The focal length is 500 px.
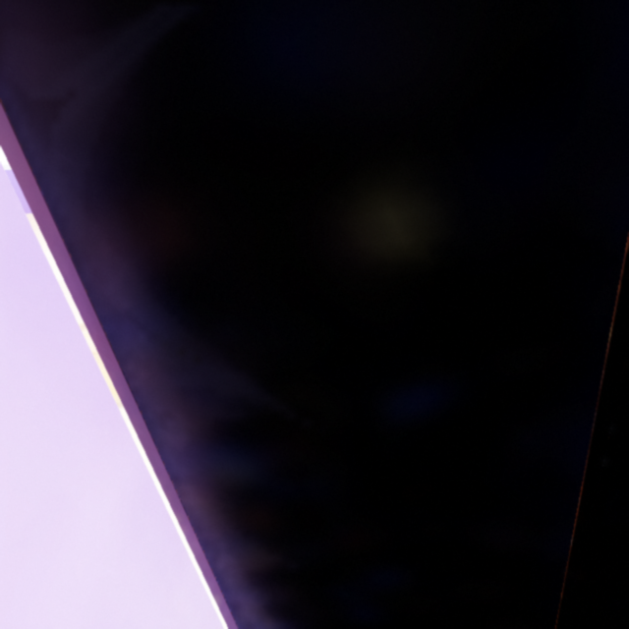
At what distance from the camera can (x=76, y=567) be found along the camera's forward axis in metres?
0.497

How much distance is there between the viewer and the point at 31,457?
1.480ft

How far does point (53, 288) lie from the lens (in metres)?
0.501

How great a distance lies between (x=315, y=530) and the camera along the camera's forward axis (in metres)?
0.922

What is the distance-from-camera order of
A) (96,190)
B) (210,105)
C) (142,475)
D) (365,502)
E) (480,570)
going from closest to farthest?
(210,105) → (96,190) → (142,475) → (365,502) → (480,570)

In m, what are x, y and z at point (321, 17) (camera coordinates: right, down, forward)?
(0.007, -0.287, 0.487)

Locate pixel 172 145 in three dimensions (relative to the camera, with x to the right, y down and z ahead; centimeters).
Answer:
(-15.9, -18.9, 56.5)

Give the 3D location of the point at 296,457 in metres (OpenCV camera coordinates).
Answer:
(-0.030, 0.233, 0.822)

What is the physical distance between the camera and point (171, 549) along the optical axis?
2.293ft

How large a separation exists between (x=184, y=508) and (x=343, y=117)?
0.728 meters

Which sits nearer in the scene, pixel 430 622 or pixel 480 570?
pixel 480 570

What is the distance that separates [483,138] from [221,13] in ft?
0.962

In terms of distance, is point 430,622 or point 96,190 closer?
point 96,190

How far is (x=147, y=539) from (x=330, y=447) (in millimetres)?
298

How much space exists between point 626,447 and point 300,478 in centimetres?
50.6

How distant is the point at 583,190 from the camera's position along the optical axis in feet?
1.828

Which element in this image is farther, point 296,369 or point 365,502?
point 365,502

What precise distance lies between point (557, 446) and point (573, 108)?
1.619ft

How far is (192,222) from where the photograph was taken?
0.613 m

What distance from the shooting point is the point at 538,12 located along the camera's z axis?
1.549 ft

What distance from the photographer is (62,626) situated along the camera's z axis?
1.543ft

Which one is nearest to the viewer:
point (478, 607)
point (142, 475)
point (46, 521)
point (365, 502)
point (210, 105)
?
point (46, 521)

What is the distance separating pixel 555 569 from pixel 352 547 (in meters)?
0.377
